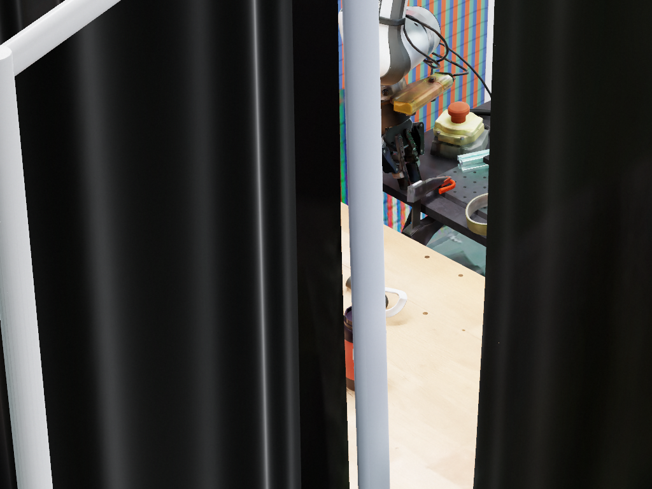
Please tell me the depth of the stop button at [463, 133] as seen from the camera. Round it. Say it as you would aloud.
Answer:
Four hundred eleven centimetres.
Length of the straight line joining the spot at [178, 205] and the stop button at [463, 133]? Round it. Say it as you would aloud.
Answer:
One hundred ninety-nine centimetres.
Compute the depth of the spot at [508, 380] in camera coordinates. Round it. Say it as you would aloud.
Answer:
Two hundred eighty centimetres.
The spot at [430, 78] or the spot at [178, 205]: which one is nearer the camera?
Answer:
The spot at [178, 205].
